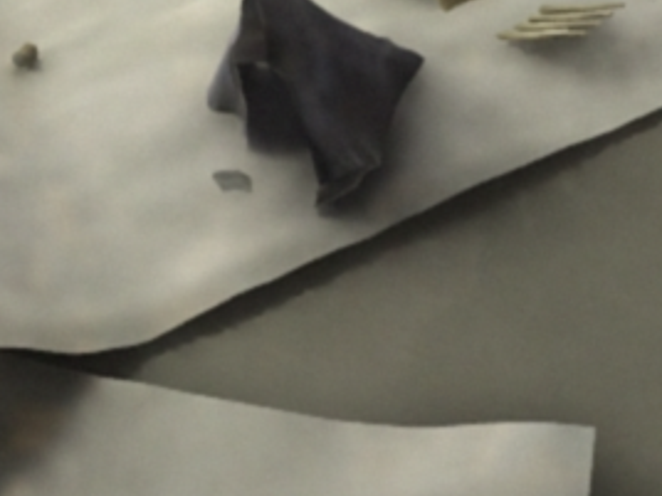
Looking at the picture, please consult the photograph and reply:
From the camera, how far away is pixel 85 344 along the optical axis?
5.54 inches

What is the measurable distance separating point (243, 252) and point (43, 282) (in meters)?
0.039

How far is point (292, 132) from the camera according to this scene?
0.188 meters

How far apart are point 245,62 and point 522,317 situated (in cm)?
11.0

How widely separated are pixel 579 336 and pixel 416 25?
11.3 cm

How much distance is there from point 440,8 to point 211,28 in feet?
0.220

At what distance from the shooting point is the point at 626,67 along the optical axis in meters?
0.200

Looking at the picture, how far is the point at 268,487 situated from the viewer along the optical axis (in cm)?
11.8

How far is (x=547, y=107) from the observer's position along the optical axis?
7.45 inches

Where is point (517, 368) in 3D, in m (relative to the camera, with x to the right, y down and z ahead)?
(0.031, 0.021, 0.135)

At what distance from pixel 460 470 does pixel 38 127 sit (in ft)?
0.480

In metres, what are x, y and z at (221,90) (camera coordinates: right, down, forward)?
(-0.027, -0.038, 0.193)

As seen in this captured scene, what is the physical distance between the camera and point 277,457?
122 mm

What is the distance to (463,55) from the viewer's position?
0.208m

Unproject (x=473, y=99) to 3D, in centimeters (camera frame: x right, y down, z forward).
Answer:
(3.4, -3.6, 19.3)

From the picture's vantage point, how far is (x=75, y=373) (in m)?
0.139

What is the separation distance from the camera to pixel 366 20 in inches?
8.78
